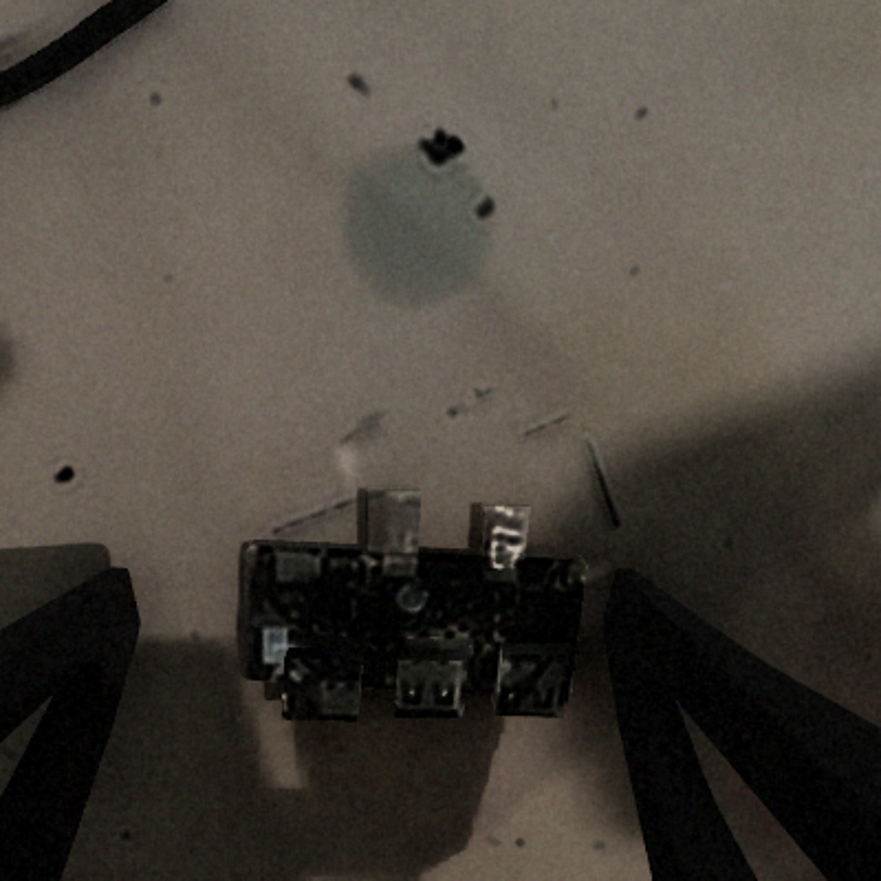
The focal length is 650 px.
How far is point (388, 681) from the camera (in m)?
0.126
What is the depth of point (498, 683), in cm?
12.2
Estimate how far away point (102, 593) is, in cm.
10.0
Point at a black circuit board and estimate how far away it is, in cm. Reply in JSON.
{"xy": [371, 591], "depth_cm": 12.3}
